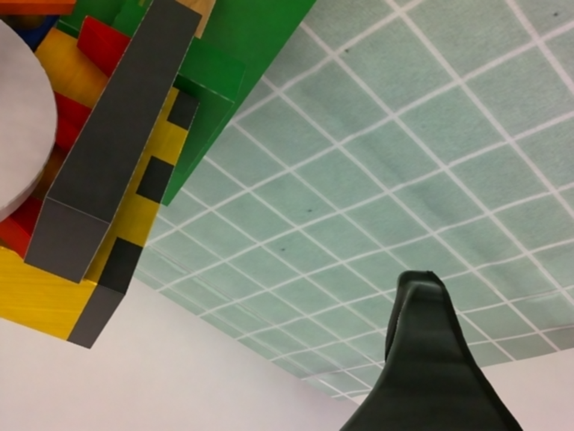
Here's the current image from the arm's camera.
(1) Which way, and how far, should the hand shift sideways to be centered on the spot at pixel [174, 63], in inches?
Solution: Best guess: 3.1 inches to the left.
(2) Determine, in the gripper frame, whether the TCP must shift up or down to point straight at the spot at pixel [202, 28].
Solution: Go up.
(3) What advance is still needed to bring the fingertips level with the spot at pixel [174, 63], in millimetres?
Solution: Estimated 24 millimetres.
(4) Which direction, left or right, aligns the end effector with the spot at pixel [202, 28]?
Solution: Left, no doubt.
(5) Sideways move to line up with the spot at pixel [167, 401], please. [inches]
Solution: Estimate: 6.5 inches to the left.
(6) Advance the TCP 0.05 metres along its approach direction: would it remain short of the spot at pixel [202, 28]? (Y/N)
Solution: Y
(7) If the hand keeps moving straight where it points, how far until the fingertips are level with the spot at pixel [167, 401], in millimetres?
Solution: The spot at pixel [167, 401] is 285 millimetres ahead.
